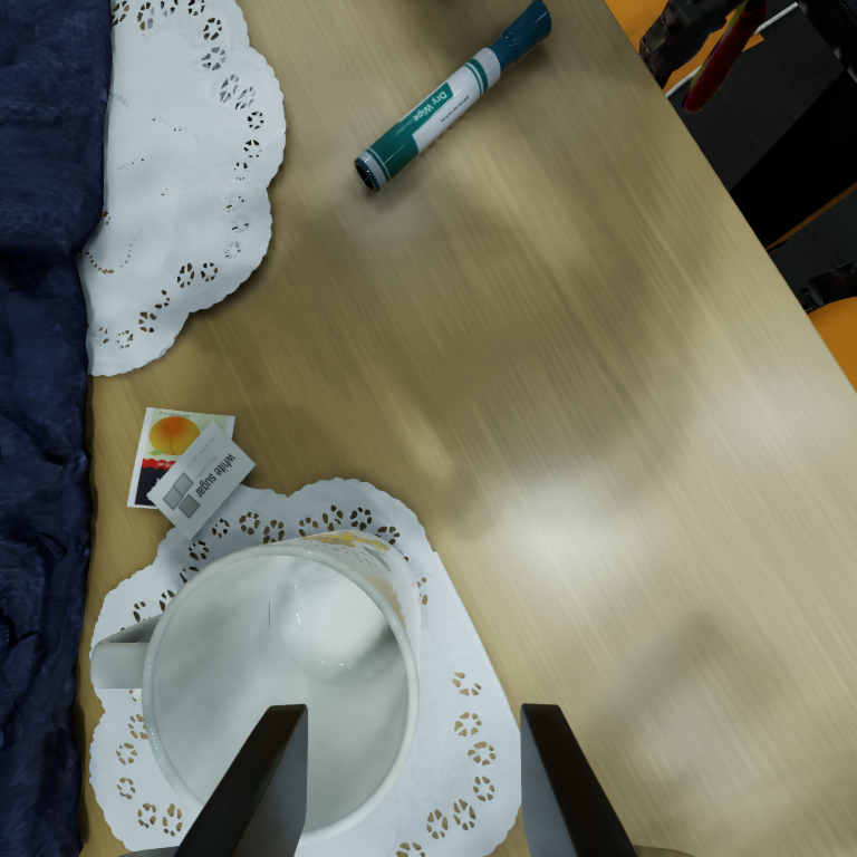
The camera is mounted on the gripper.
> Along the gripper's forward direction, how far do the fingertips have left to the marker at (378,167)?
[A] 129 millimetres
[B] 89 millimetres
[A]
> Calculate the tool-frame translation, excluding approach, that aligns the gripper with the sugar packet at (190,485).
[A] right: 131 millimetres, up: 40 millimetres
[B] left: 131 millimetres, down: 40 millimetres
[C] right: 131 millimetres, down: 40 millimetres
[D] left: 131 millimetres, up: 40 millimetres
[D]
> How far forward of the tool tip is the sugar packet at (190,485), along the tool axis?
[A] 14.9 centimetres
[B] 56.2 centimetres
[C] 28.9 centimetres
[A]
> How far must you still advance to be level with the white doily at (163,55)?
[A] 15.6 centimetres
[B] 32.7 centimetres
[A]
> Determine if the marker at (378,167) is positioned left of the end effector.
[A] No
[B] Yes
[B]
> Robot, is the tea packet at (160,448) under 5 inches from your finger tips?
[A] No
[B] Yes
[A]
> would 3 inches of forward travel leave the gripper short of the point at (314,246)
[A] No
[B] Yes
[B]
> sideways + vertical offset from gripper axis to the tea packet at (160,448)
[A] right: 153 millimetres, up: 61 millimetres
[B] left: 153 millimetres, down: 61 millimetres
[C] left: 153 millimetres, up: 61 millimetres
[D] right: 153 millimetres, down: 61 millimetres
[C]
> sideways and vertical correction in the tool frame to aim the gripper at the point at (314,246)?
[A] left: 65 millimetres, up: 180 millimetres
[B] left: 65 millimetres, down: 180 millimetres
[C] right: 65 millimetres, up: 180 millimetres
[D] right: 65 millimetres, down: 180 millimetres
[A]
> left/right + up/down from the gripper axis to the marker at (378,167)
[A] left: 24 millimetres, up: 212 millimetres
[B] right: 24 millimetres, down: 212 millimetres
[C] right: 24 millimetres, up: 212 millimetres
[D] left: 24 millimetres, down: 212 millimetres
[A]
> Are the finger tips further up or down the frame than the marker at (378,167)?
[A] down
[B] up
[A]
